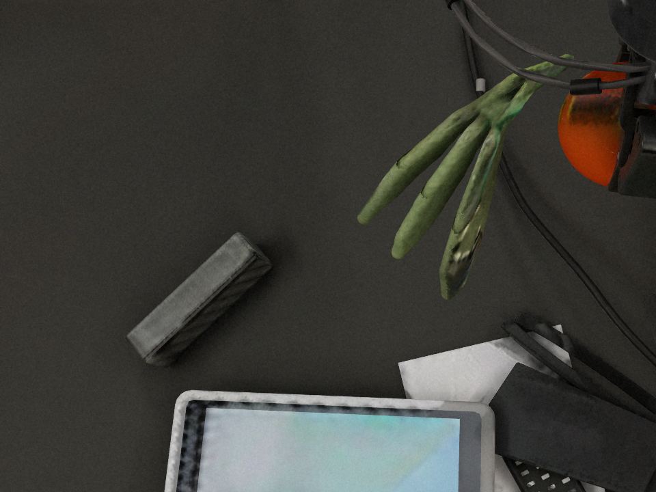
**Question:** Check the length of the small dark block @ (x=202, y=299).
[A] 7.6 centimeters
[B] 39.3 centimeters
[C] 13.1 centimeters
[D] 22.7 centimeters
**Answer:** C

